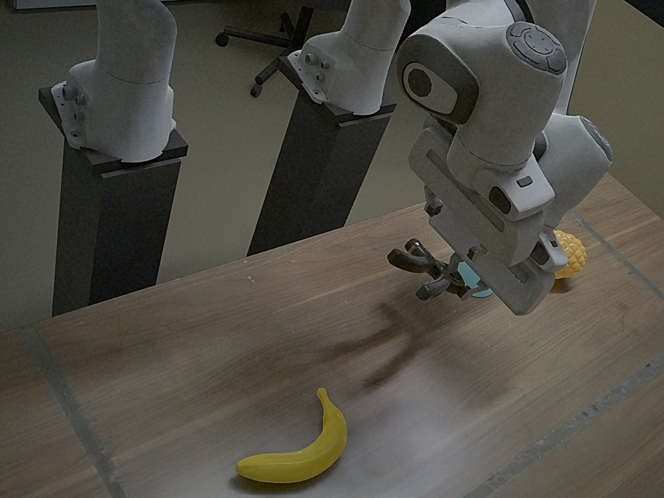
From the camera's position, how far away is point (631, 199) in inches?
63.52

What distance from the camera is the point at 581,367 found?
3.928ft

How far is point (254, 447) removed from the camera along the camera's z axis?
3.024ft

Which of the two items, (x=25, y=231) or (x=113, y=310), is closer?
(x=113, y=310)

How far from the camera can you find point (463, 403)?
42.18 inches

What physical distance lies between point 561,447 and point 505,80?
0.573m

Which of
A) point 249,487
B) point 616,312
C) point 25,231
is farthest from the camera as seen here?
point 25,231

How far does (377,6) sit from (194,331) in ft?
2.274

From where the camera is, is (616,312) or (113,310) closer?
(113,310)

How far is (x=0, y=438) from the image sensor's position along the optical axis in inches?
32.87

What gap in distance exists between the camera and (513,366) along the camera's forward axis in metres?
1.155

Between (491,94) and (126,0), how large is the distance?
53.6 centimetres

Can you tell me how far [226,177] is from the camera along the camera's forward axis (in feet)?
8.606

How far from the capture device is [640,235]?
1.524 meters

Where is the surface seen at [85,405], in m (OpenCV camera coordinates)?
(-0.294, 0.187, 0.894)

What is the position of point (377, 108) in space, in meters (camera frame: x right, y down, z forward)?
(0.093, -0.286, 1.522)

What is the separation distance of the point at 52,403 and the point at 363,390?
404 mm
